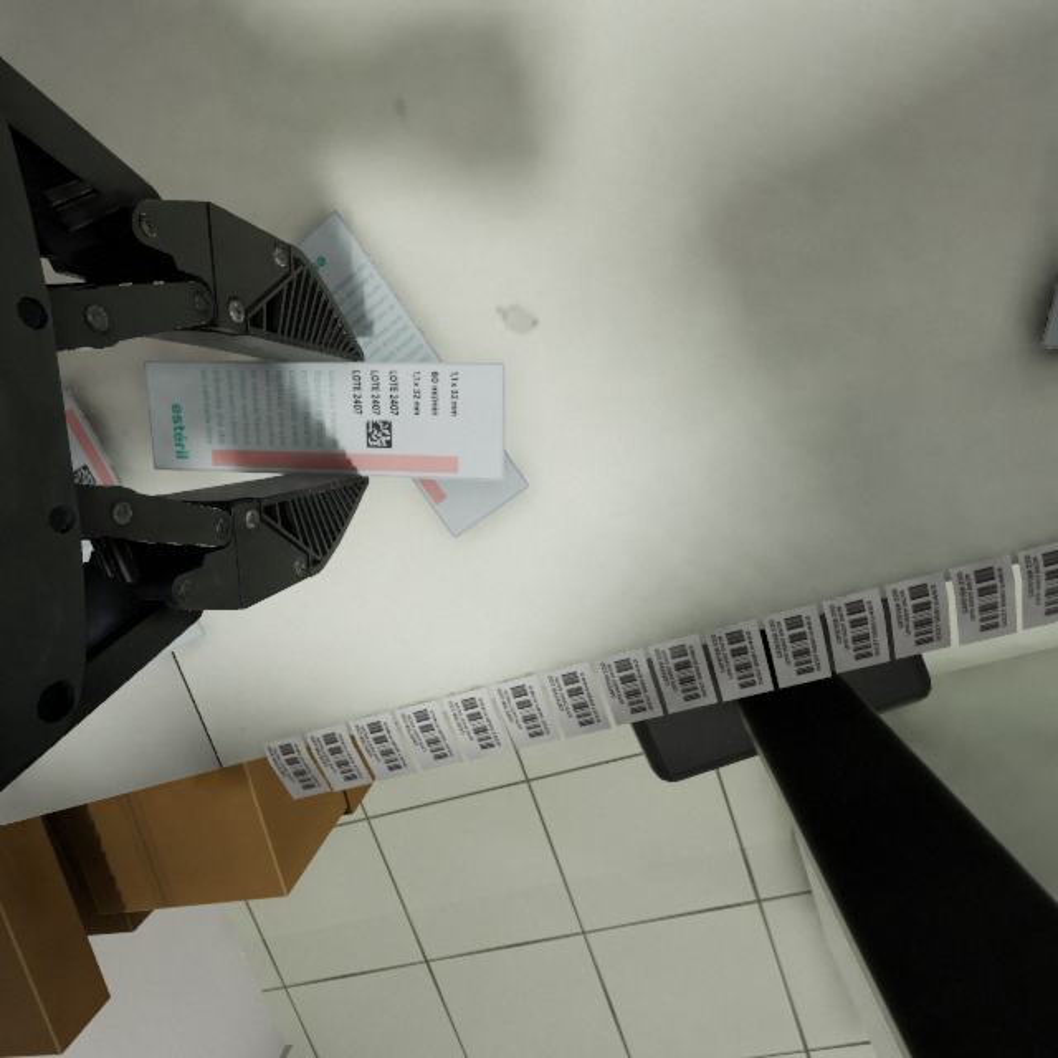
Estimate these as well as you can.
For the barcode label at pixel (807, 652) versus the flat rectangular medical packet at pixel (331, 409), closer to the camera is the flat rectangular medical packet.
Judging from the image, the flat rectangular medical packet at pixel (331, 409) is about 12.4 cm long.
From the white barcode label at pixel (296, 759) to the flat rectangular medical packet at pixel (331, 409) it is 16.8 cm.
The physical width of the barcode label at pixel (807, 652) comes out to 2.0 cm.
